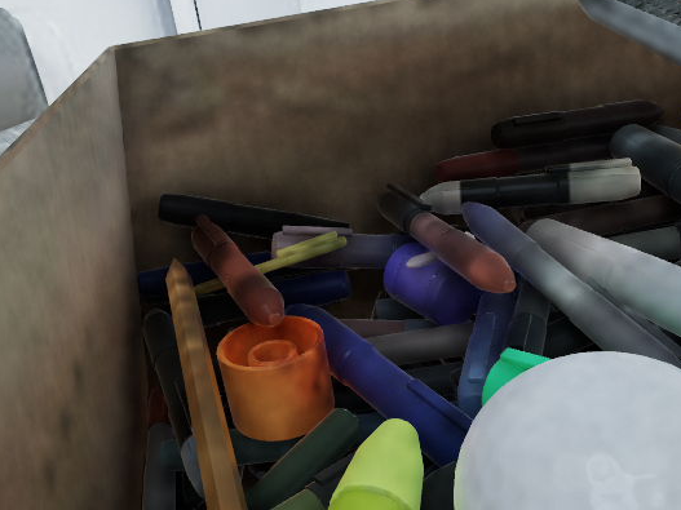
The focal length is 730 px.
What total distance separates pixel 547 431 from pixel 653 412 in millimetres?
12

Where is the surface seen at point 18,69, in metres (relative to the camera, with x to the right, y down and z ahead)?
(-0.818, -0.471, 1.820)

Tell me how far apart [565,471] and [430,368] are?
0.329 feet

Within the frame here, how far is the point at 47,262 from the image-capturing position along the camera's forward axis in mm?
129

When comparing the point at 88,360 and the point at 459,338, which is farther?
the point at 459,338

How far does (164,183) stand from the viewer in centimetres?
22.8

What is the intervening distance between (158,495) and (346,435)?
0.158ft

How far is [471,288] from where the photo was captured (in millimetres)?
199

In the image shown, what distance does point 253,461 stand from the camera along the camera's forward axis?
17.3 centimetres

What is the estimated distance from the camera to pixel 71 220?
0.491 ft

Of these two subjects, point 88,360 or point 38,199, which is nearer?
point 38,199

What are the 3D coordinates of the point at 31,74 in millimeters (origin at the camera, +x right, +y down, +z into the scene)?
(-801, -466, 1857)

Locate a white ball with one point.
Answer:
(642, 457)

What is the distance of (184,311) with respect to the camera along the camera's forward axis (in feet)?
0.594

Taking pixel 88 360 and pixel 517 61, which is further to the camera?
pixel 517 61

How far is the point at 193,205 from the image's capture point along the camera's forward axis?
0.725 feet

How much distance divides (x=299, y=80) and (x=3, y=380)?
15.2cm

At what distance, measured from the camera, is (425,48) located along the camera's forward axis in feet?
0.772
